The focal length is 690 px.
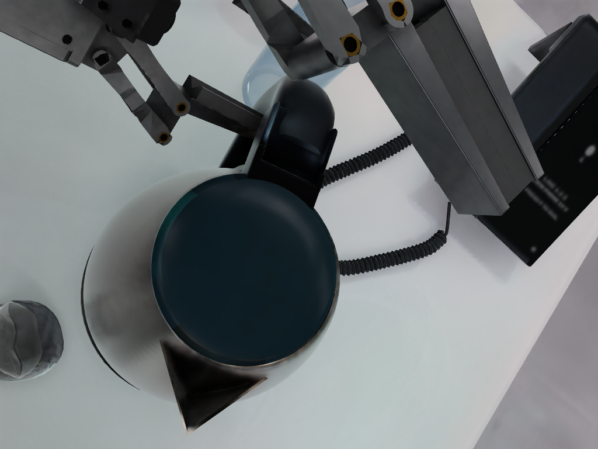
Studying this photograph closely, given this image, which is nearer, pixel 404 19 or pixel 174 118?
pixel 404 19

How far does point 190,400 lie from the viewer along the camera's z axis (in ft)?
1.22

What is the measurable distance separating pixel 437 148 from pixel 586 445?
5.098 feet

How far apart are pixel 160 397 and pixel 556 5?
5.298 feet

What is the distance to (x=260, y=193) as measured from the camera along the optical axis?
340 millimetres

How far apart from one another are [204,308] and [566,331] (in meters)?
1.43

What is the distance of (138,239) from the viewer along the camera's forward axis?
35.5 centimetres

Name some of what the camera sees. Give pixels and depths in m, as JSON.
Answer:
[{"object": "steel electric kettle", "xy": [180, 309], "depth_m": 0.319}, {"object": "black coiled phone cord", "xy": [393, 261], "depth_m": 0.586}]

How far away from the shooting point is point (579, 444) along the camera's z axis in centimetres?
153.8

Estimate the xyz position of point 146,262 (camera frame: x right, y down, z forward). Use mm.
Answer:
(-75, 19, 340)

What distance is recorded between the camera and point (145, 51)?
1.085 ft

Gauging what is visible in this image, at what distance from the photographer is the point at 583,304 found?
1.60m

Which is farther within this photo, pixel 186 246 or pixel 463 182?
pixel 186 246

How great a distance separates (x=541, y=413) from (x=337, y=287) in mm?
1324

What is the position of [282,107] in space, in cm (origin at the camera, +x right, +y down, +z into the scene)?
(-0.9, -6.2, 36.5)

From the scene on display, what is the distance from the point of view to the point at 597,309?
5.280 feet

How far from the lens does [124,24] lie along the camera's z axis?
0.28m

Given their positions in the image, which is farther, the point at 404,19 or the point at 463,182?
the point at 463,182
